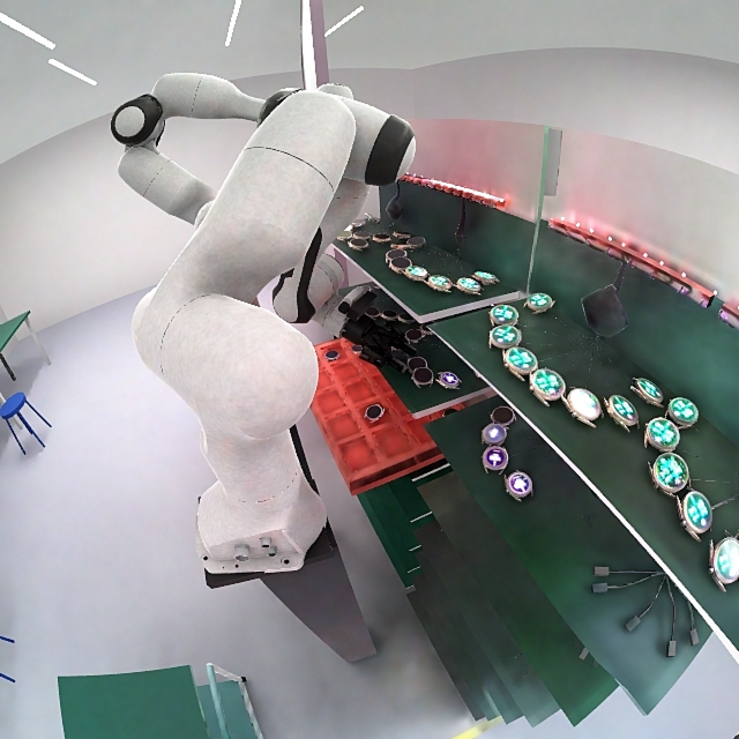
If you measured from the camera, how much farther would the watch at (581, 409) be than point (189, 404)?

By about 0.078m.

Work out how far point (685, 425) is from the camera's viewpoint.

About 0.338m.

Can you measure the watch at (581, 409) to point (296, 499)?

~0.373m

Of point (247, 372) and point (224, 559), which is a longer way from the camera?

Point (224, 559) is farther.

